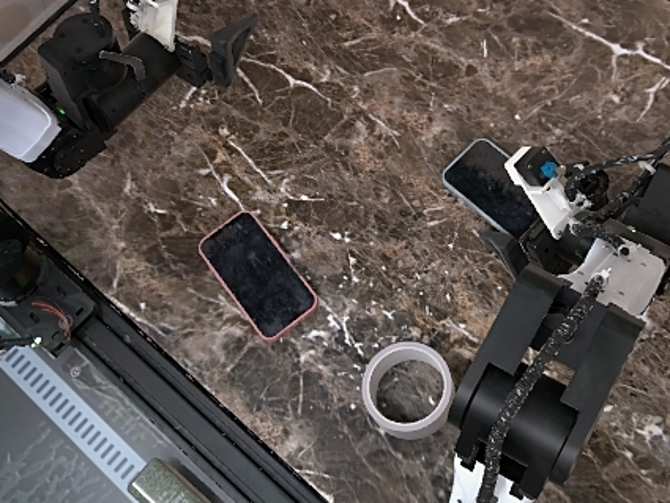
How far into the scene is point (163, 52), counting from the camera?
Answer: Roughly 40.9 inches
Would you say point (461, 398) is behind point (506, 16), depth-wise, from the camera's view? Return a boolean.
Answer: False
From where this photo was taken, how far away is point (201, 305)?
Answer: Roughly 42.9 inches
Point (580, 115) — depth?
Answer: Roughly 42.6 inches
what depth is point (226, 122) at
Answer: Roughly 46.1 inches
